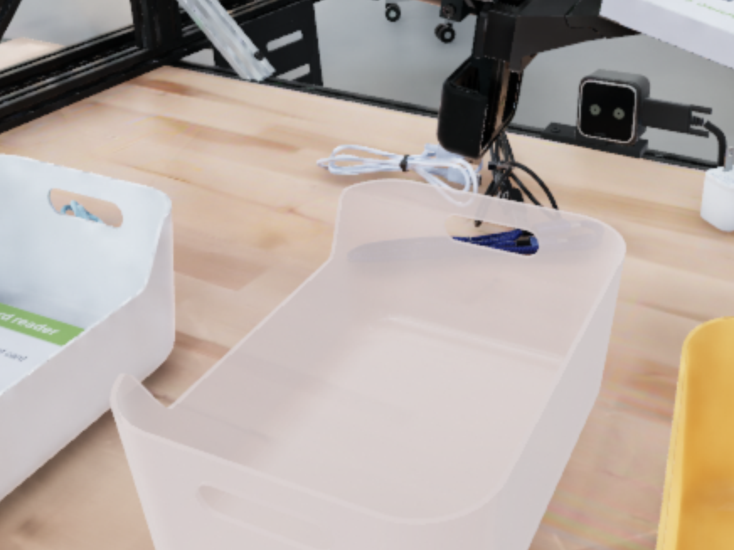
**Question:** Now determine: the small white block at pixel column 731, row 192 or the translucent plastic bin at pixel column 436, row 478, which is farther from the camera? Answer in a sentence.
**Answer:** I'd go with the small white block.

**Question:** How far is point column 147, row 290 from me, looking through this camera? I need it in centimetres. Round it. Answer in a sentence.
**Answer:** It's roughly 43 cm from the lens.

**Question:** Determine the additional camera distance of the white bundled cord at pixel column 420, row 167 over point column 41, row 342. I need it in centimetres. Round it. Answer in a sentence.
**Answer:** It's 16 cm farther away.

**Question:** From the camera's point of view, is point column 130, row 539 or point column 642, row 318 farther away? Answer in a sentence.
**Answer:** Point column 642, row 318, it's more distant.

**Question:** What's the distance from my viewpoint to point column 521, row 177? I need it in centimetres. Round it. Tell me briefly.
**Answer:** Around 64 cm.

